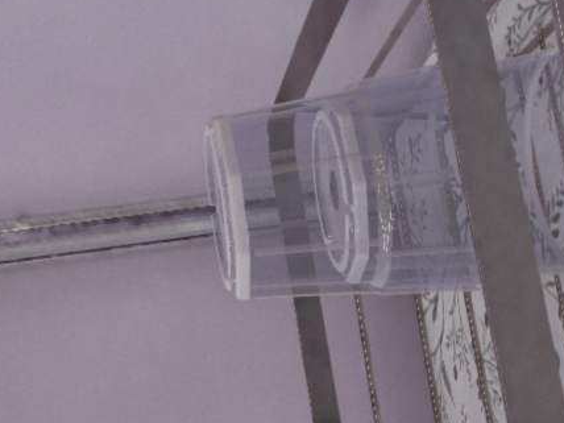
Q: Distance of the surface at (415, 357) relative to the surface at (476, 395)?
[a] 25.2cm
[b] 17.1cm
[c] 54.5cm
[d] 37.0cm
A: b
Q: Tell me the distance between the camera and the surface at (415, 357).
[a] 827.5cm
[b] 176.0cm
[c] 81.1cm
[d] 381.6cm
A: c
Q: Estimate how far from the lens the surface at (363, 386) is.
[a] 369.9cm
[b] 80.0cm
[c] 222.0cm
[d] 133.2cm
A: b
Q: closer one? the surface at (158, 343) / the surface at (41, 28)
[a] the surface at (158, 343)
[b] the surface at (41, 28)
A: b
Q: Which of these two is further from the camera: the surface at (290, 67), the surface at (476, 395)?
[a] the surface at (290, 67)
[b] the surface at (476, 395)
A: b
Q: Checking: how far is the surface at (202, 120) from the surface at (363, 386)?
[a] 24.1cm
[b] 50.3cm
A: a
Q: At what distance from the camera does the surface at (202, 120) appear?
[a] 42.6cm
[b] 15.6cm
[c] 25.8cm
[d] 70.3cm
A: d
